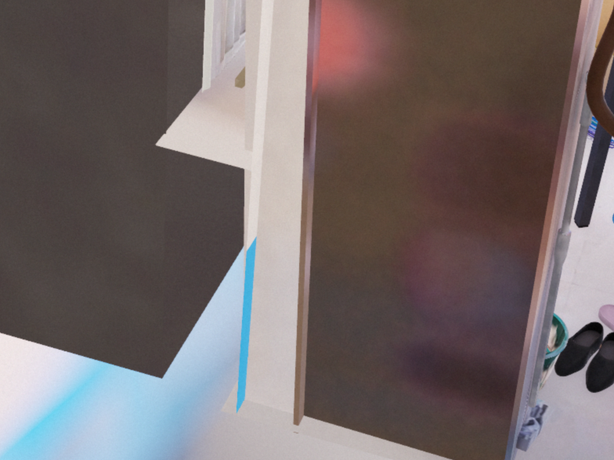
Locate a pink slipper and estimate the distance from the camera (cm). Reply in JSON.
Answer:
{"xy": [609, 315], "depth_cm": 437.3}

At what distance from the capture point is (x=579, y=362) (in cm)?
415.8

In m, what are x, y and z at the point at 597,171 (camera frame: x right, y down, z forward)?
(0.994, -0.200, 4.632)

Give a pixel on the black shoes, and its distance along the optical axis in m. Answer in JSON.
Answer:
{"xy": [608, 370], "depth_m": 4.123}

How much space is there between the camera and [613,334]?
13.938ft

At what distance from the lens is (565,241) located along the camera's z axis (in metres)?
3.446

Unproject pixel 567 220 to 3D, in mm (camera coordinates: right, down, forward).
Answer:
(656, -25, 3416)

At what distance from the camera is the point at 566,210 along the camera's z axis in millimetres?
3401

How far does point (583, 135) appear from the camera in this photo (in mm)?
3271

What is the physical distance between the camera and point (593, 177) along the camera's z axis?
4.641 meters

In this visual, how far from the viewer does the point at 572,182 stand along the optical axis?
335.3 centimetres

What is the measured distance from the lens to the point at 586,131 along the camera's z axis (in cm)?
326.6
